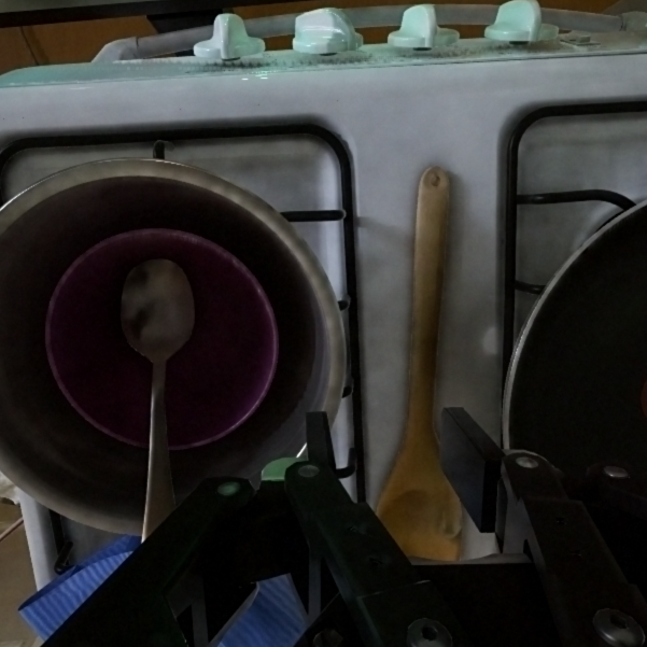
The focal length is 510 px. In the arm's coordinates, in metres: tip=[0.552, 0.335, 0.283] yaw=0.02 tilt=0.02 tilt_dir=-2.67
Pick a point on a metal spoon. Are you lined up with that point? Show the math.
Metal spoon: pixel (153, 298)
Where the gripper would land: (335, 312)
Gap right in the picture ≈ -0.112 m
Gap up in the picture ≈ 0.023 m
Picture right, in the arm's axes = (cos(yaw), sin(yaw)) = (cos(0.02), sin(0.02)) = (1.000, 0.020)
Picture up, in the arm's axes = (-sin(yaw), cos(yaw)) = (-0.020, 1.000)
Move = gap right × picture right + gap up × picture up = -0.112 × (1.000, 0.020) + 0.023 × (-0.020, 1.000) = (-0.112, 0.021) m
Target = tip + move = (0.552, 0.335) + (-0.112, 0.021) = (0.440, 0.356) m
Distance to move = √((-0.112)² + 0.021²) = 0.114 m
Lined up (within 0.02 m)? 0.114 ≥ 0.02, so no
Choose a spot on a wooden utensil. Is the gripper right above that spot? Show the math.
Wooden utensil: pixel (429, 506)
Where the gripper would land: (335, 312)
Gap right in the picture ≈ 0.066 m
Gap up in the picture ≈ -0.142 m
Picture right, in the arm's axes = (cos(yaw), sin(yaw)) = (cos(0.02), sin(0.02)) = (1.000, 0.020)
Picture up, in the arm's axes = (-sin(yaw), cos(yaw)) = (-0.020, 1.000)
Move = gap right × picture right + gap up × picture up = 0.066 × (1.000, 0.020) + (-0.142) × (-0.020, 1.000) = (0.069, -0.141) m
Target = tip + move = (0.552, 0.335) + (0.069, -0.141) = (0.621, 0.194) m
Distance to move = √(0.069² + (-0.141)²) = 0.157 m
Lined up (within 0.02 m)? 0.157 ≥ 0.02, so no
